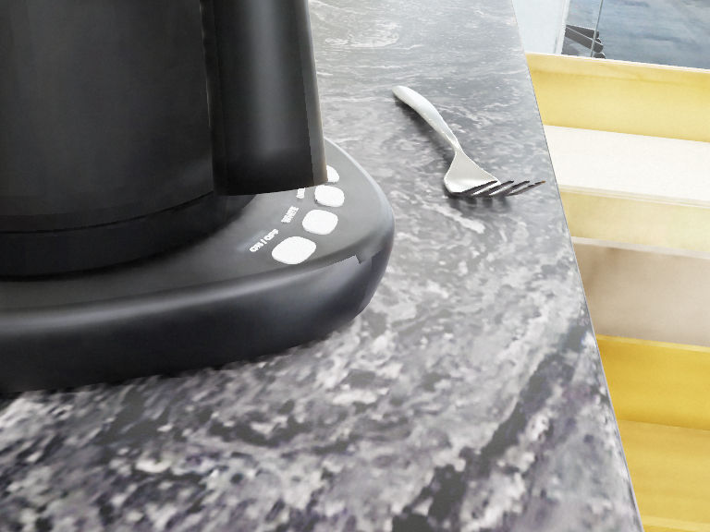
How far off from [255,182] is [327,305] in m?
0.09

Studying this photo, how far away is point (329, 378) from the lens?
241 mm

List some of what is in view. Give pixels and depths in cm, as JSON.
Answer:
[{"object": "silver fork", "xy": [458, 176], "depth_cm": 37.4}]

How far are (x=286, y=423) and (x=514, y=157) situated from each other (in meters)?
0.23

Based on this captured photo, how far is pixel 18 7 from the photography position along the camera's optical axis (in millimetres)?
196

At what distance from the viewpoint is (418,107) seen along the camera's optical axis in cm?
44.0

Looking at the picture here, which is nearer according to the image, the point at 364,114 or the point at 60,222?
the point at 60,222

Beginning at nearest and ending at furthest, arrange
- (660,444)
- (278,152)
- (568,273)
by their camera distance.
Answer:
(278,152)
(568,273)
(660,444)

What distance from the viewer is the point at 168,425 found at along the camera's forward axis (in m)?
0.22

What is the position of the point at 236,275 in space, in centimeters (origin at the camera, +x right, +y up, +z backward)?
(-3.2, -0.3, -22.9)

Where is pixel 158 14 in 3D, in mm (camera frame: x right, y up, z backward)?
(-49, 63, -210)

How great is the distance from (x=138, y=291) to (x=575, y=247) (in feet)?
1.15

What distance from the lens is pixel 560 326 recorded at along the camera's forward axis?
0.901 ft

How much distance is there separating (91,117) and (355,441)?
0.345 feet

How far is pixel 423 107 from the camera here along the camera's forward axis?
1.445ft

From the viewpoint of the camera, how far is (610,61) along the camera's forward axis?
0.89 metres

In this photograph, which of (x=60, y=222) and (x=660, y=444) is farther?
(x=660, y=444)

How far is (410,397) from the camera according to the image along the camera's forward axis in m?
0.23
